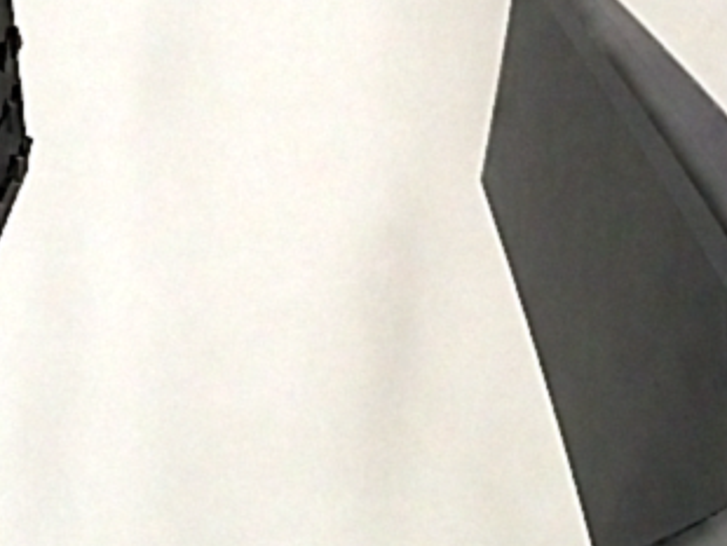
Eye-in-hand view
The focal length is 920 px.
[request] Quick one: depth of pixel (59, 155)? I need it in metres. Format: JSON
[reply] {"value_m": 0.144}
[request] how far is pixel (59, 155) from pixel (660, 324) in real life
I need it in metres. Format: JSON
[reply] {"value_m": 0.115}
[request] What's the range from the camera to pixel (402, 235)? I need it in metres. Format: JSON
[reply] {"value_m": 0.152}
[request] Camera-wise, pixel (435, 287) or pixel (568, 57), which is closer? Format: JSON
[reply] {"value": "pixel (568, 57)"}
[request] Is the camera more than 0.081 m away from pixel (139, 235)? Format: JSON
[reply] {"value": true}
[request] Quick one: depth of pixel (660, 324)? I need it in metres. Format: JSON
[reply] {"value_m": 0.052}
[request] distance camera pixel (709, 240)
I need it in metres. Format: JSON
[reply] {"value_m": 0.048}
